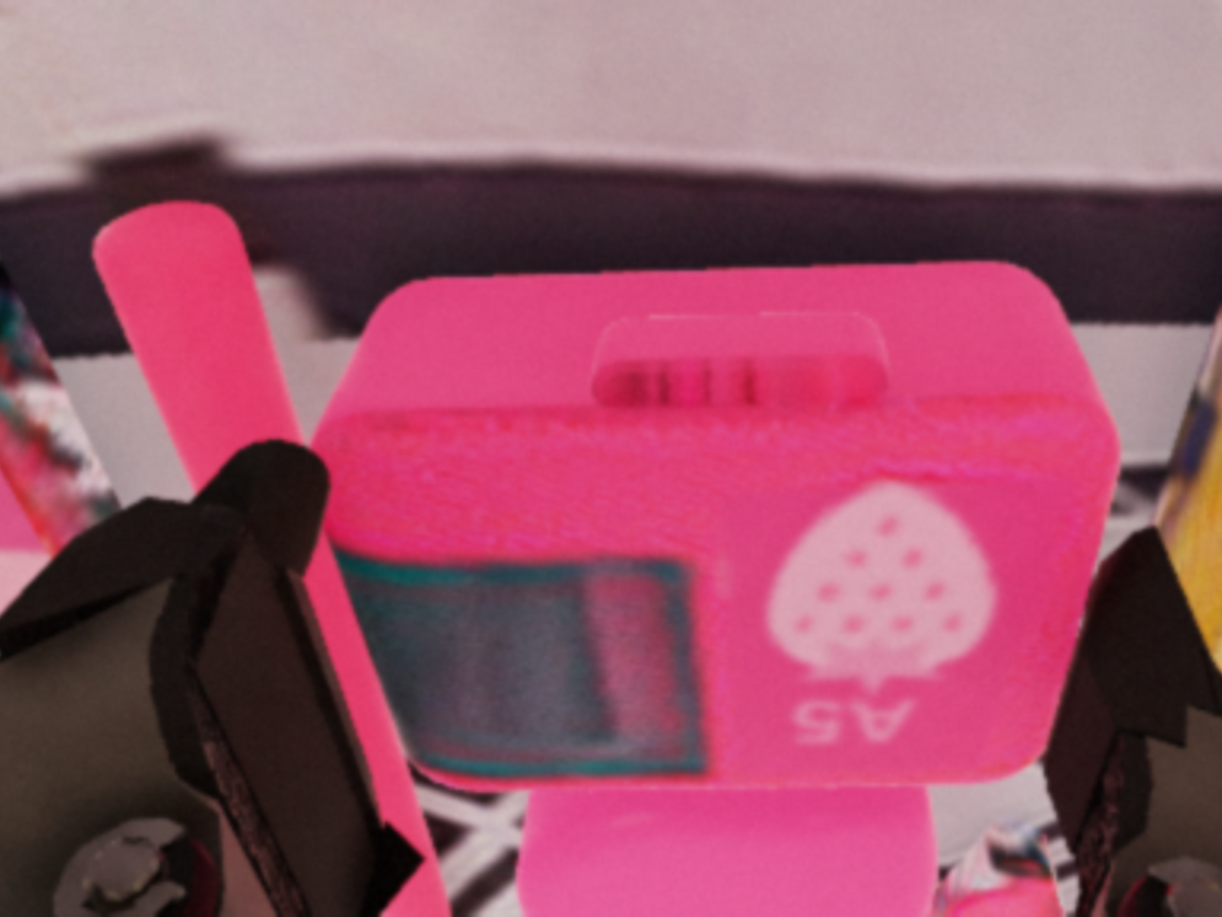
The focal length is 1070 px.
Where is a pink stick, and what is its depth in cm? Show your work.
Pixel: (224, 393)
Endpoints: (140, 363), (263, 310)
Size in the image = sqrt((263 - 140)^2 + (363 - 310)^2) = 134 px
Actual size: about 1.6 cm
Distance = focal length * actual size / size in the image = 1070 * 1.6 / 134 = 12.8 cm
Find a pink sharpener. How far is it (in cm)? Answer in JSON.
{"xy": [669, 495], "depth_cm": 10.9}
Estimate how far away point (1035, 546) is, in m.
0.113
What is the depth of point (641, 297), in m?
0.121
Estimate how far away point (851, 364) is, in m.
0.103
